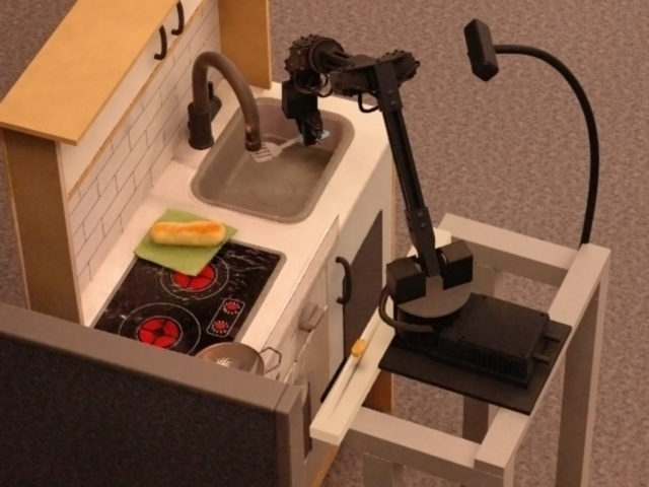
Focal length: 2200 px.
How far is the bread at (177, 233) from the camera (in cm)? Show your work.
True size ≈ 10.2 cm
Endpoints: (150, 233), (224, 233)
Size in the image = 224 − 150 = 74 px
Depth = focal length × true size ÷ size in the image = 2200 × 10.2 ÷ 74 = 303.2 cm
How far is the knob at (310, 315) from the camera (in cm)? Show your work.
True size ≈ 4.2 cm
Endpoints: (302, 330), (318, 304)
Size in the image = √((318 − 302)² + (330 − 304)²) = 31 px
Depth = focal length × true size ÷ size in the image = 2200 × 4.2 ÷ 31 = 298.1 cm
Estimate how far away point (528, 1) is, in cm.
440.9
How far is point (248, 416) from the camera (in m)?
2.518
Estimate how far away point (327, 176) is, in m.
3.103
